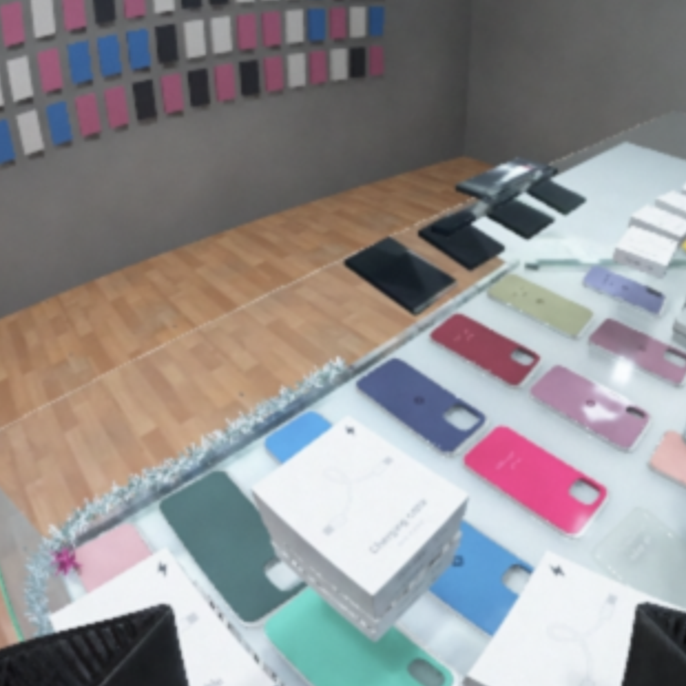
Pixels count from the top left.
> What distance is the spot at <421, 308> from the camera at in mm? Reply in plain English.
In camera coordinates, the spot at <421, 308> has a depth of 435 mm.
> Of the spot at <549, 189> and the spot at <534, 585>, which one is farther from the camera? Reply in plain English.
Of the spot at <534, 585> and the spot at <549, 189>, the one sitting further away is the spot at <549, 189>.
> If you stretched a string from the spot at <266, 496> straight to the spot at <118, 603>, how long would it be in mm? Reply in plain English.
Taking depth into account, the spot at <266, 496> and the spot at <118, 603> are 87 mm apart.
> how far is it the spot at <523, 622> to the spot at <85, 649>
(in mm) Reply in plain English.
The actual distance between the spot at <523, 622> and the spot at <85, 649> is close to 159 mm.
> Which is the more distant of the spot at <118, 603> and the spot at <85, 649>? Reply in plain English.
In this photo, of the spot at <118, 603> and the spot at <85, 649>, the more distant one is the spot at <118, 603>.
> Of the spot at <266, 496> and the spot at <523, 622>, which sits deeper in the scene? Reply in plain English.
Between the spot at <266, 496> and the spot at <523, 622>, the more distant from the lens is the spot at <266, 496>.
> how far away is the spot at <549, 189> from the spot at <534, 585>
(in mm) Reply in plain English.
Between the spot at <534, 585> and the spot at <549, 189>, the distance is 602 mm.
